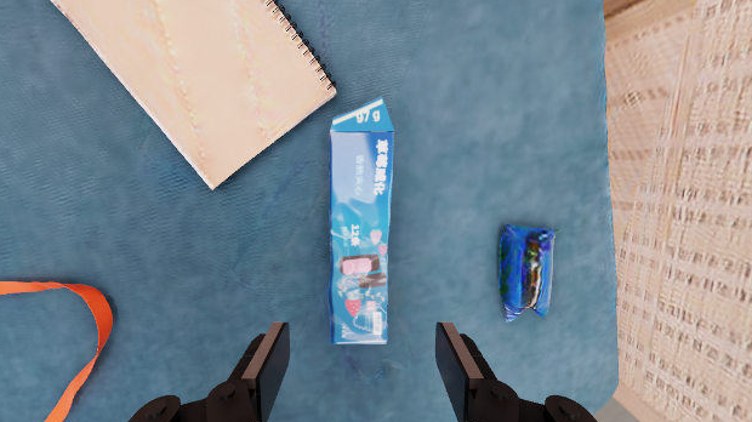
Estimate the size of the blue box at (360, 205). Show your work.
Actual size ≈ 22.1 cm
Edge pixels: (359, 344), (361, 104)
Apparent size = √((361 - 359)² + (344 - 104)²) = 240 px
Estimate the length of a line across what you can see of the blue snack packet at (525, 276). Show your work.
Actual size ≈ 9.1 cm
Edge pixels: (522, 311), (530, 228)
Apparent size = √((530 - 522)² + (311 - 228)²) = 83 px
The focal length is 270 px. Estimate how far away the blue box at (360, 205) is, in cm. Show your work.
Distance = focal length · actual size / apparent size = 270 · 22.1 / 240 = 24.9 cm
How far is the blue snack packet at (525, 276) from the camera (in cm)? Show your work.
Distance = focal length · actual size / apparent size = 270 · 9.1 / 83 = 29.6 cm
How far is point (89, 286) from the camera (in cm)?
26.9
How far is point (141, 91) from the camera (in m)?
0.243
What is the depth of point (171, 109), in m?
0.247
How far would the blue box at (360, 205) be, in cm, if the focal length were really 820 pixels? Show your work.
Distance = focal length · actual size / apparent size = 820 · 22.1 / 240 = 75.5 cm
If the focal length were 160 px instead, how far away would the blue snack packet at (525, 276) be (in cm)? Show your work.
Distance = focal length · actual size / apparent size = 160 · 9.1 / 83 = 17.5 cm
